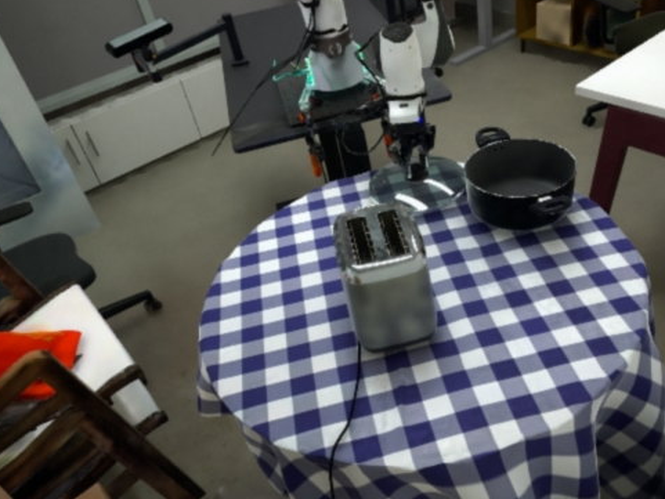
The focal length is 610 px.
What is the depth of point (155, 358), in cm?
223.0
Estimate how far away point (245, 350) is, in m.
1.165
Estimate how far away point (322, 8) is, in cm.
155.7
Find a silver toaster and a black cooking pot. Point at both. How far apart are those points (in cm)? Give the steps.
Silver toaster: pixel (382, 248), depth: about 105.6 cm
Black cooking pot: pixel (510, 184), depth: about 148.6 cm
Gap across the image: about 33.6 cm
Depth gap = 148.6 - 105.6 = 43.0 cm
Straight-line distance = sqrt(gap across the image^2 + depth gap^2) = sqrt(33.6^2 + 43.0^2) = 54.6 cm
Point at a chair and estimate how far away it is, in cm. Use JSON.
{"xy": [111, 358], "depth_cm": 142.2}
